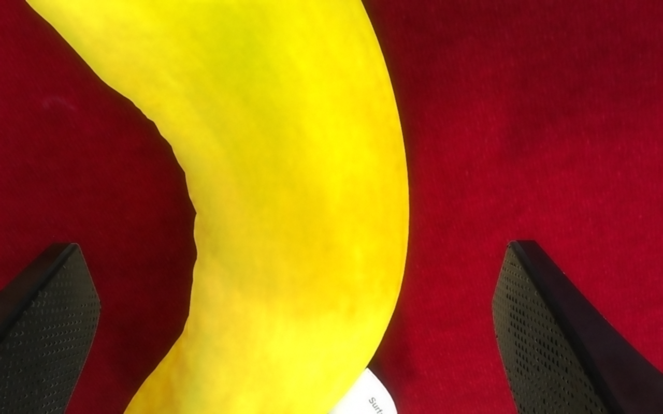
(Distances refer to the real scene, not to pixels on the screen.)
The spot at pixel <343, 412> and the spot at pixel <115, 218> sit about 8.6cm from each other.
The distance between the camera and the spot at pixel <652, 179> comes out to 15.7cm.
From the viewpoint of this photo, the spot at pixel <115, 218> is 16.3cm away.
